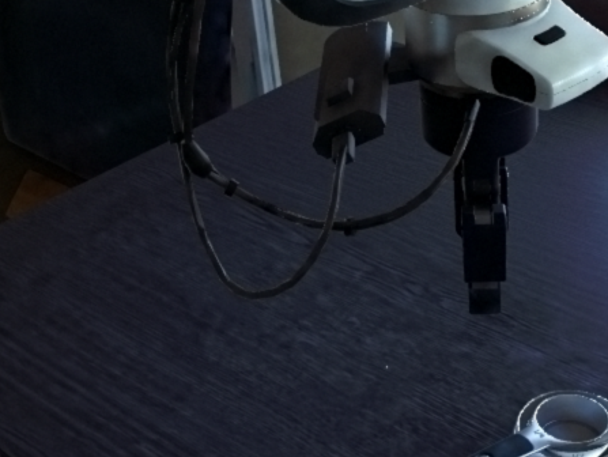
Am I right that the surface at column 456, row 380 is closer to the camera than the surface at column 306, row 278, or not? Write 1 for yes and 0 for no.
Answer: 1
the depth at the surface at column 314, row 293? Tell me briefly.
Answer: Estimated at 1175 mm.
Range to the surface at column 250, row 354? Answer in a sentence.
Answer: That's 1097 mm.
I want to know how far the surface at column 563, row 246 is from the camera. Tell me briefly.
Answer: About 1202 mm.
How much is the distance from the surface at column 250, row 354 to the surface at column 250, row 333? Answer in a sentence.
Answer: It's about 33 mm.
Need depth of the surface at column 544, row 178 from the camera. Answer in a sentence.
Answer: I'd estimate 1332 mm.
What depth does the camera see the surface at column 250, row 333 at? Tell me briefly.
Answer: 1125 mm or so.
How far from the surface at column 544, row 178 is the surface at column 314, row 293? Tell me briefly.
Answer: Straight line: 342 mm.
